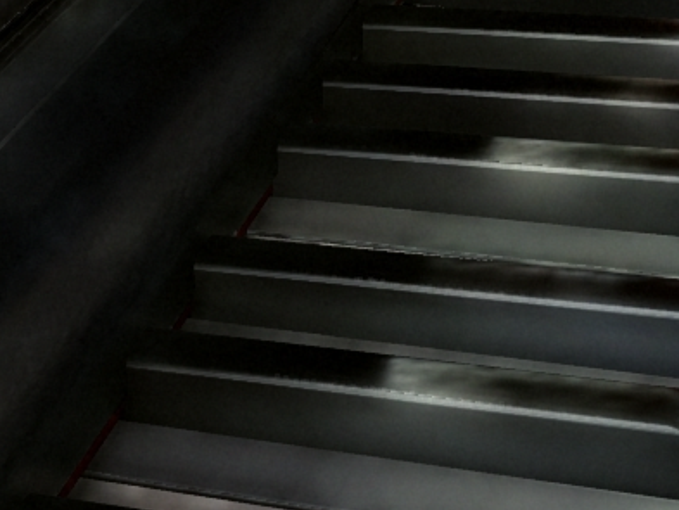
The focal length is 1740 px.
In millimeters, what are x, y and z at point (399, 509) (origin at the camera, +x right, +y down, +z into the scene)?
(9, 37, 255)

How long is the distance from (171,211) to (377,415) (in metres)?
0.06

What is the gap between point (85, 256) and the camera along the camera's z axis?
269 mm

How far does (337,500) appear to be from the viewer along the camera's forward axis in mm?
258

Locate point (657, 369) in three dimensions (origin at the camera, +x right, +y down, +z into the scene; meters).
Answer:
(0.051, 0.018, 0.277)

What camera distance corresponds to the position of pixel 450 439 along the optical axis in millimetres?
262

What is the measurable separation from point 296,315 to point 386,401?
38 mm

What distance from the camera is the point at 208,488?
0.26 meters

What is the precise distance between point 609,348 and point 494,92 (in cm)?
7.9

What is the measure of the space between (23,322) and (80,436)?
0.84 inches

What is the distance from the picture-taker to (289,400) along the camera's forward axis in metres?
0.27

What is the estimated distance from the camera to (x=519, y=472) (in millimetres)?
261

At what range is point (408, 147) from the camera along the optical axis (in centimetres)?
32.3

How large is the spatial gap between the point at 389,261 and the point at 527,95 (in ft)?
0.21

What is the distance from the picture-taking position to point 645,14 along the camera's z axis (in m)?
0.40

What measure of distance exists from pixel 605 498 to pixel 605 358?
3.3 cm

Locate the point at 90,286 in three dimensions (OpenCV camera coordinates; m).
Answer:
(-0.039, 0.005, 0.270)

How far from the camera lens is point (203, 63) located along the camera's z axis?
0.31m
